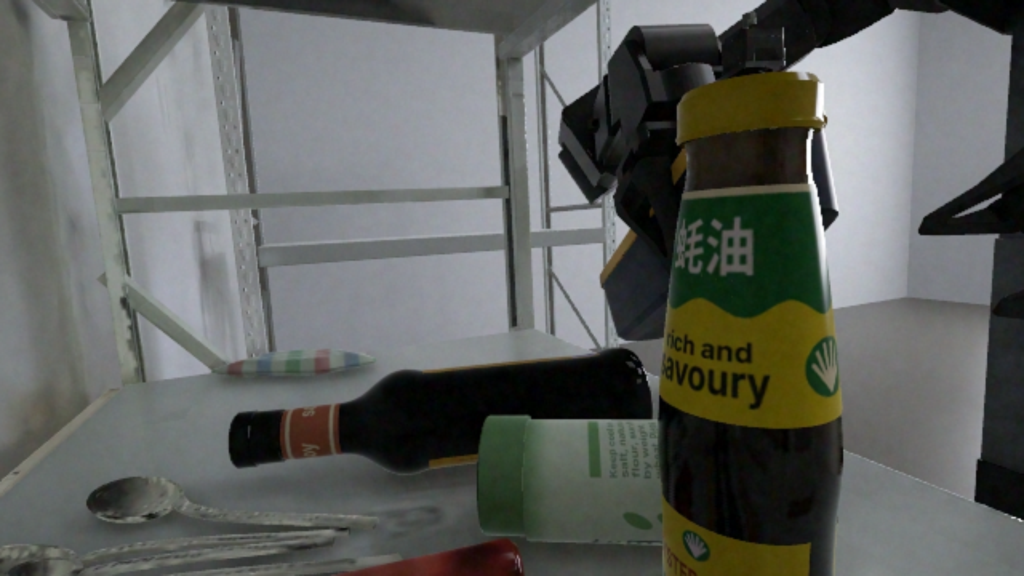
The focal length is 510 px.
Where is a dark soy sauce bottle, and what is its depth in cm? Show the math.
Position in the image: (378, 420)
Endpoints: (228, 454), (647, 378)
Size in pixels = √((647 - 228)² + (454 - 378)²) = 426 px
True size ≈ 24.5 cm
Distance = focal length × true size / size in pixels = 510 × 24.5 / 426 = 29.3 cm
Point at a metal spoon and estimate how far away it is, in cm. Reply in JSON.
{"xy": [247, 551], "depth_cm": 23.2}
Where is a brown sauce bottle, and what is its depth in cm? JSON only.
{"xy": [746, 389], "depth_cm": 13.1}
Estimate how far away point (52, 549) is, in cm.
23.9
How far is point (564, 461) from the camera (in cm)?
22.5
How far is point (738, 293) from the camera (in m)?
0.131
